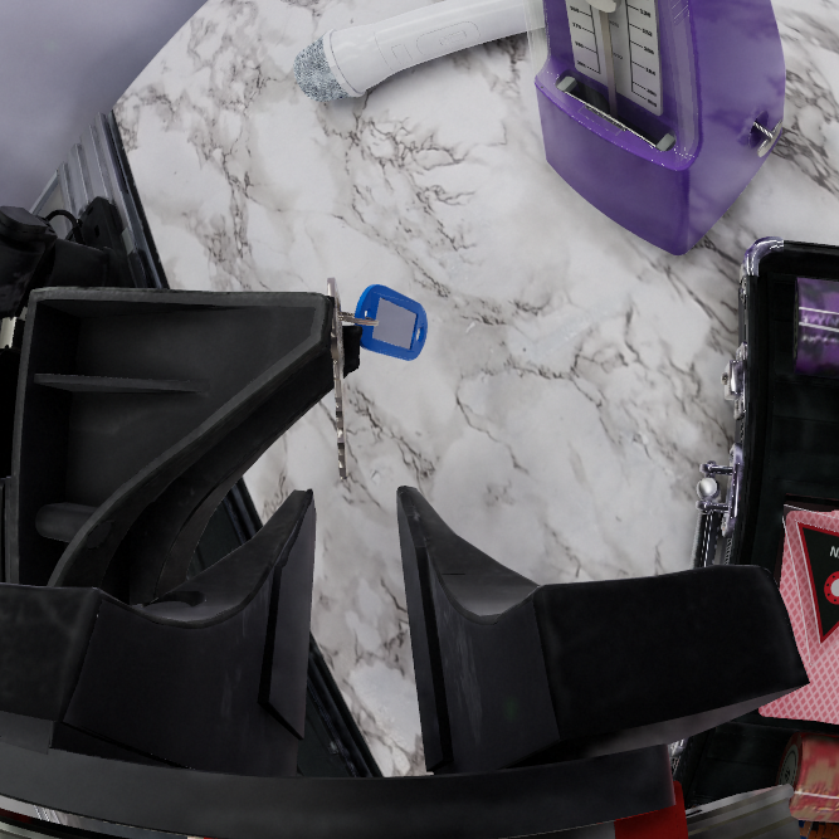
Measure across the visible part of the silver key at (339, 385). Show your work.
Actual size ≈ 5.1 cm
Edge pixels: (332, 276), (345, 479)
Size in the image = sqrt((345 - 332)^2 + (479 - 276)^2) = 203 px
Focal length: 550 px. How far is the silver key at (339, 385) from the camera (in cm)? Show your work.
Depth = focal length * actual size / size in the image = 550 * 5.1 / 203 = 13.8 cm
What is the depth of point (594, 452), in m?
0.24
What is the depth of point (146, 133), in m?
0.44
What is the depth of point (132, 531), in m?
0.18
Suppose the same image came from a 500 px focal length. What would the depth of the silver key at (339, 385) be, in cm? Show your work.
Depth = focal length * actual size / size in the image = 500 * 5.1 / 203 = 12.6 cm
